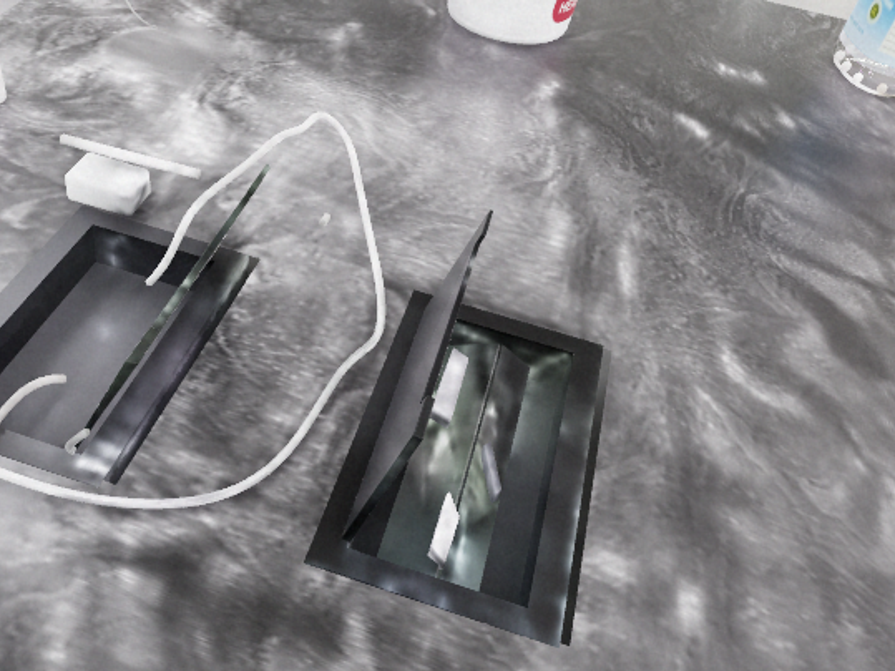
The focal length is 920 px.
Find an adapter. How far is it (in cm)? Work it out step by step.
Position in the image: (112, 195)
Edge pixels: (68, 172), (147, 195)
Size in the image = sqrt((147 - 68)^2 + (195 - 172)^2) = 82 px
Physical size ≈ 5.5 cm
Depth = focal length * physical size / size in the image = 920 * 5.5 / 82 = 61.7 cm
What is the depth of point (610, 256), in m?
0.68
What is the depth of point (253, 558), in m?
0.46
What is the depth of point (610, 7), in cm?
100.8
